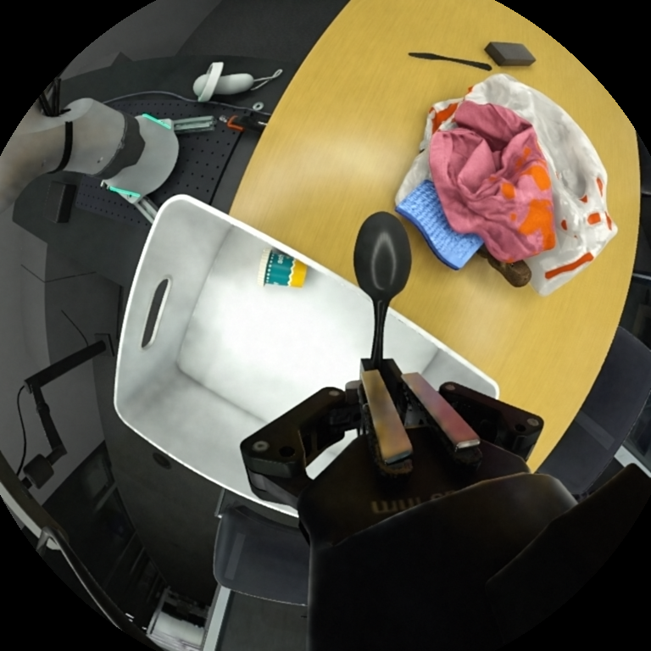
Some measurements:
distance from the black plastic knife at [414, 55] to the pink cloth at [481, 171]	27.9 cm
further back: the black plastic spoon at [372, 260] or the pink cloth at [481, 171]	The pink cloth
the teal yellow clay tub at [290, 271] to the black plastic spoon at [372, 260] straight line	17.9 cm
